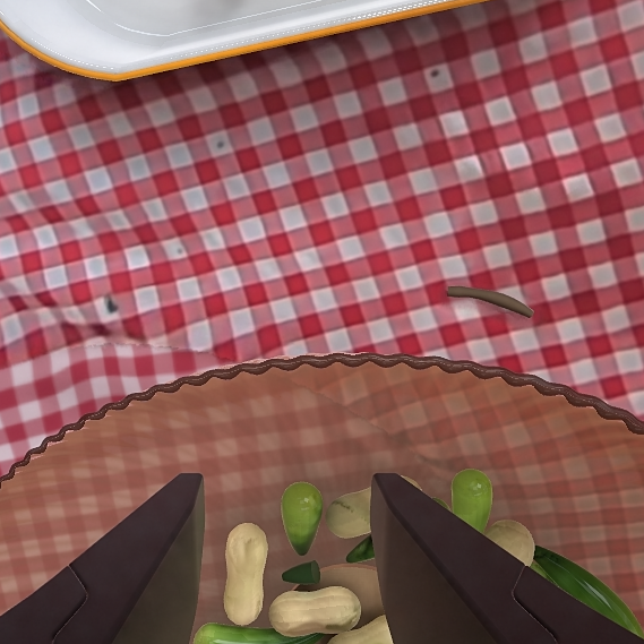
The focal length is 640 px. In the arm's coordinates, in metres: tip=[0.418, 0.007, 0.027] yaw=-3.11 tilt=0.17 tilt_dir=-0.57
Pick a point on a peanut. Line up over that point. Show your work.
Peanut: at (305, 610)
Spot straight below the gripper: (314, 378)
Error right in the picture ≈ -0.004 m
Error up in the picture ≈ -0.097 m
Picture right, in the arm's axes = (cos(yaw), sin(yaw)) = (cos(-3.11), sin(-3.11)) = (-1.000, -0.032)
Picture up, in the arm's axes = (-sin(yaw), cos(yaw)) = (0.032, -1.000)
Move = error right * picture right + error up * picture up = -0.004 * (-1.000, -0.032) + (-0.097) * (0.032, -1.000) = (0.001, 0.097) m
New position = tip + move = (0.418, 0.007) + (0.001, 0.097) = (0.419, 0.104) m
Length of the move = sqrt(0.001^2 + 0.097^2) = 0.097 m
Lined up already (within 0.02 m)? 0.097 >= 0.02, so no
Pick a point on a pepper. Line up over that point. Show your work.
Pepper: at (307, 497)
Spot straight below the gripper: (314, 378)
Error right in the picture ≈ -0.004 m
Error up in the picture ≈ -0.049 m
Picture right, in the arm's axes = (cos(yaw), sin(yaw)) = (cos(-3.11), sin(-3.11)) = (-1.000, -0.032)
Picture up, in the arm's axes = (-sin(yaw), cos(yaw)) = (0.032, -1.000)
Move = error right * picture right + error up * picture up = -0.004 * (-1.000, -0.032) + (-0.049) * (0.032, -1.000) = (0.002, 0.049) m
New position = tip + move = (0.418, 0.007) + (0.002, 0.049) = (0.420, 0.056) m
Length of the move = sqrt(0.002^2 + 0.049^2) = 0.049 m
Lined up already (within 0.02 m)? 0.049 >= 0.02, so no
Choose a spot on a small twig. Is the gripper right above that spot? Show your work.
Small twig: at (486, 294)
Spot straight below the gripper: (314, 378)
Error right in the picture ≈ 0.056 m
Error up in the picture ≈ 0.019 m
Picture right, in the arm's axes = (cos(yaw), sin(yaw)) = (cos(-3.11), sin(-3.11)) = (-1.000, -0.032)
Picture up, in the arm's axes = (-sin(yaw), cos(yaw)) = (0.032, -1.000)
Move = error right * picture right + error up * picture up = 0.056 * (-1.000, -0.032) + 0.019 * (0.032, -1.000) = (-0.055, -0.021) m
New position = tip + move = (0.418, 0.007) + (-0.055, -0.021) = (0.363, -0.014) m
Length of the move = sqrt((-0.055)^2 + (-0.021)^2) = 0.059 m
Lined up (within 0.02 m)? 0.059 >= 0.02, so no
